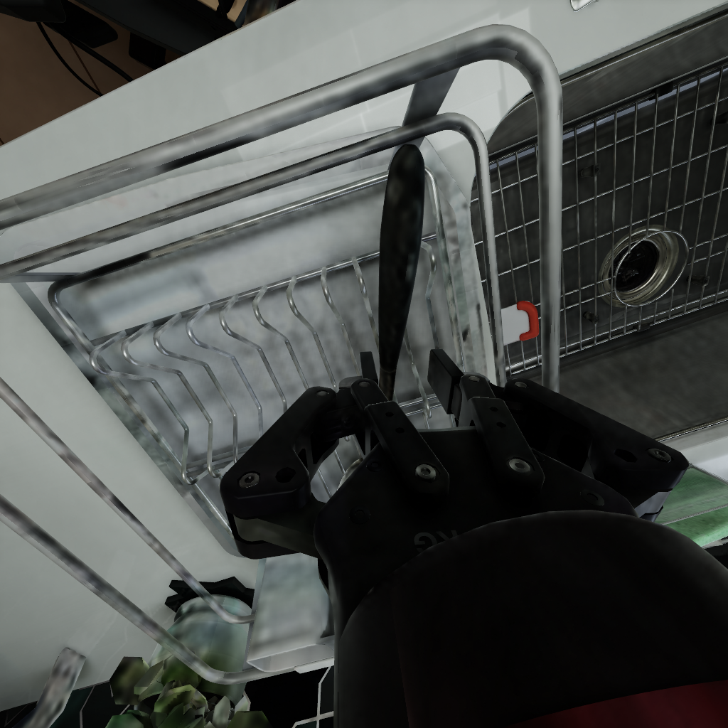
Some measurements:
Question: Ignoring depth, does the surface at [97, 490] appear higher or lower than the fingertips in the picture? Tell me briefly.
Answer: In the picture, the surface at [97, 490] appears lower than the fingertips.

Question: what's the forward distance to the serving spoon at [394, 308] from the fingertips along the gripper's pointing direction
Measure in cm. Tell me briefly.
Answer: 1.6 centimetres more.

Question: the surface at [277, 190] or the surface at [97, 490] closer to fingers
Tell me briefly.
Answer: The surface at [277, 190] is the nearer one.

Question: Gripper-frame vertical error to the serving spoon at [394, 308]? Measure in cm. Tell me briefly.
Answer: Target offset 3.0 centimetres up.

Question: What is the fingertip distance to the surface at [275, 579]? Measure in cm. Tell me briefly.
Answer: About 26.3 centimetres straight-line.

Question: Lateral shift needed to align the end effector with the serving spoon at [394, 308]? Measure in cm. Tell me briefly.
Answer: Around 0.2 centimetres to the left.

